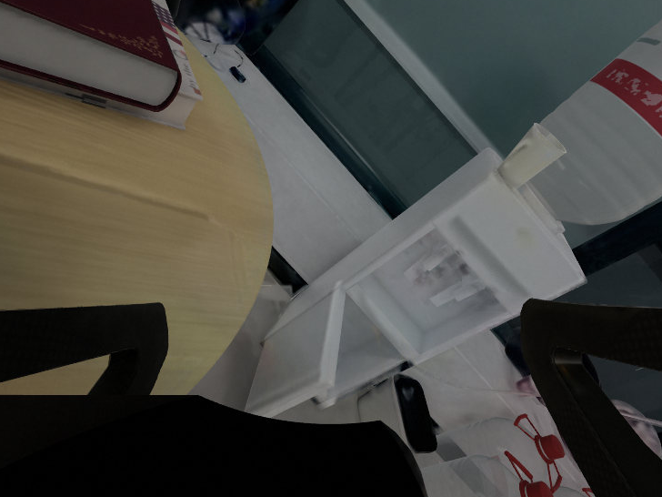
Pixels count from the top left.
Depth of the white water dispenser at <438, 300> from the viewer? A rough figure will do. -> 0.95 m
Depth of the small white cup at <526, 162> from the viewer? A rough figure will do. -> 0.69 m
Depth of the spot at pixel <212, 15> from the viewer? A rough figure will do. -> 1.15 m
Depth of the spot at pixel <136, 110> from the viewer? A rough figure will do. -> 0.32 m
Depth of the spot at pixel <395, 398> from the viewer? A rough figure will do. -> 1.19 m
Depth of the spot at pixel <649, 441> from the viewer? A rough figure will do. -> 1.23 m
